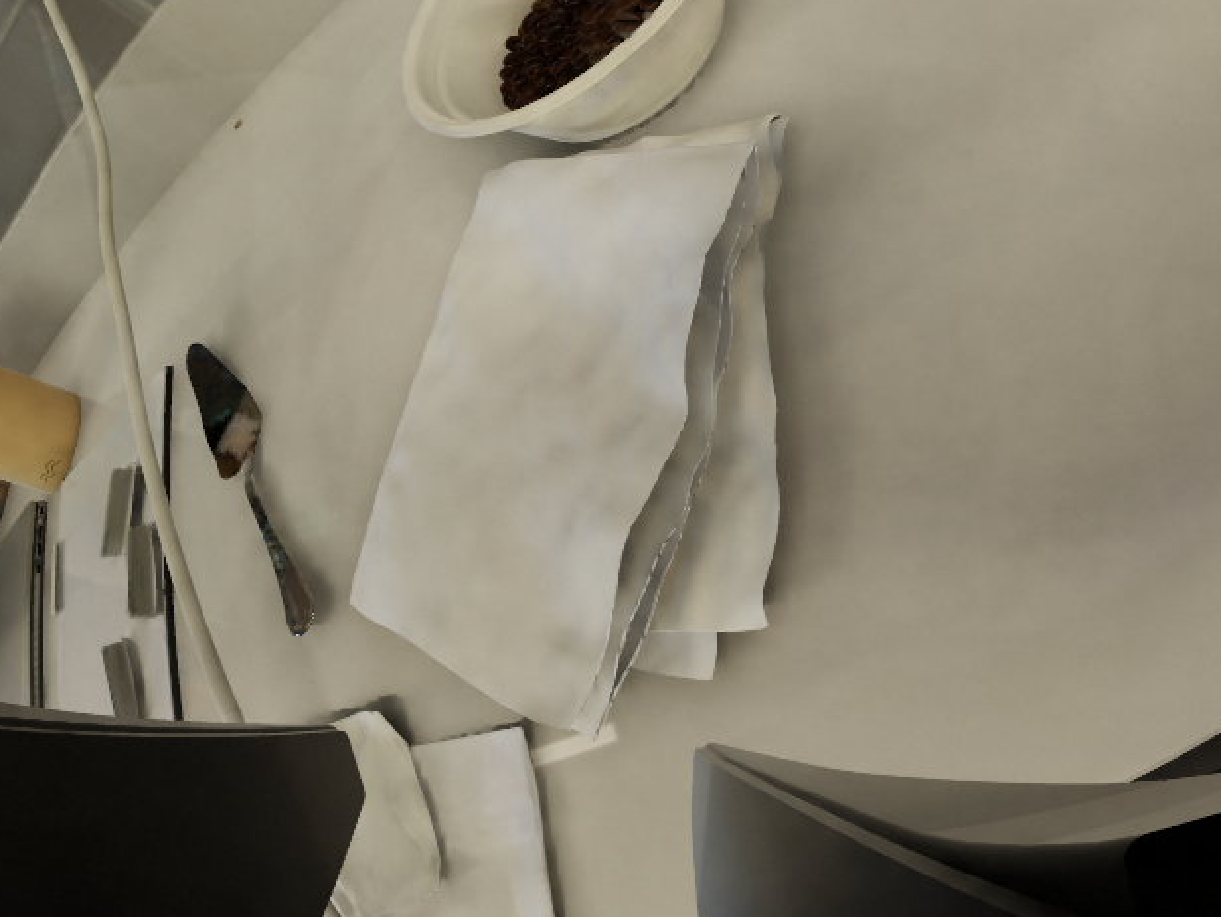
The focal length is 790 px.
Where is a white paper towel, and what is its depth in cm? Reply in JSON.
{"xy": [589, 368], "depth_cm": 24.3}
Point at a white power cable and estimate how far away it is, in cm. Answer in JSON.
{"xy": [170, 534], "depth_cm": 28.7}
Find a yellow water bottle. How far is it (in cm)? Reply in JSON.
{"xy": [34, 441], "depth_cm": 50.2}
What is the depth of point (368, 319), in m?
0.349
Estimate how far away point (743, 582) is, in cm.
19.7
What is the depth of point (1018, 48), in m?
0.220
